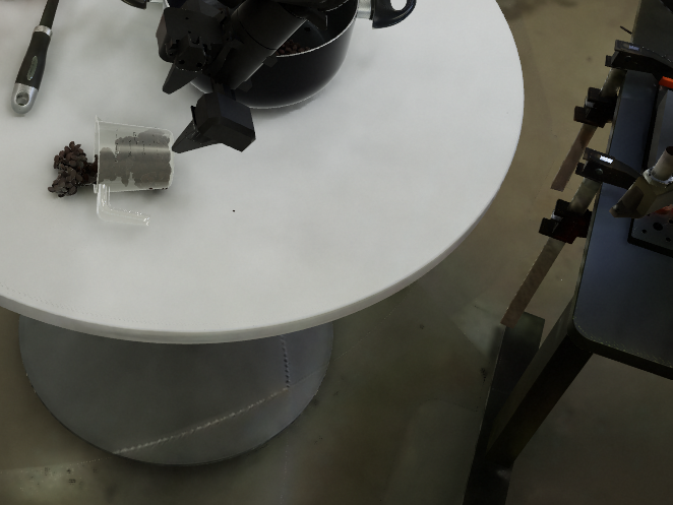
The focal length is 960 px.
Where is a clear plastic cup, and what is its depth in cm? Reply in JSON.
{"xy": [131, 149], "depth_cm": 106.1}
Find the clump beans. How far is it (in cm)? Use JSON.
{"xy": [71, 179], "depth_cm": 108.7}
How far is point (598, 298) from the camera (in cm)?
96.0
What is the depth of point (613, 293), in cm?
96.5
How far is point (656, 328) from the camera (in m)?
0.946
